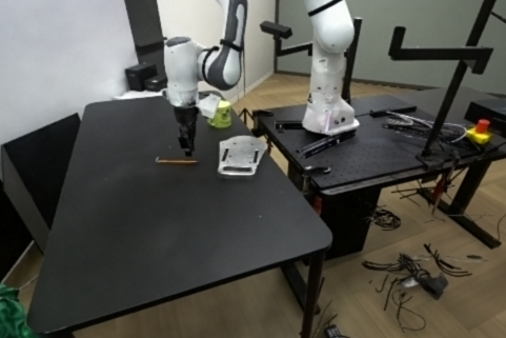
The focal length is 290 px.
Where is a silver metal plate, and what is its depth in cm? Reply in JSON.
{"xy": [238, 152], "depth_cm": 108.8}
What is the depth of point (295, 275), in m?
1.540
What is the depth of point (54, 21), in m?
1.520
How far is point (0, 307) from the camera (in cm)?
54.2
